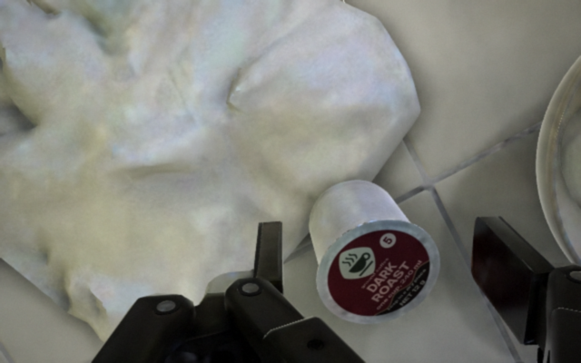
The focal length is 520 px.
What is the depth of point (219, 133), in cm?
22.7
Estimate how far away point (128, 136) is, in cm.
21.4
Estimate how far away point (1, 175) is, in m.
0.22
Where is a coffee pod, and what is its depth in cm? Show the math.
Position in the image: (368, 275)
Opposite edges: (313, 206), (414, 308)
Apparent size = √((414 - 313)² + (308 - 206)²) = 144 px
True size ≈ 5.9 cm
Distance = focal length · true size / apparent size = 520 · 5.9 / 144 = 21.3 cm
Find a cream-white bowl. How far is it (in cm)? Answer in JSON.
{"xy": [555, 121], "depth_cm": 18.1}
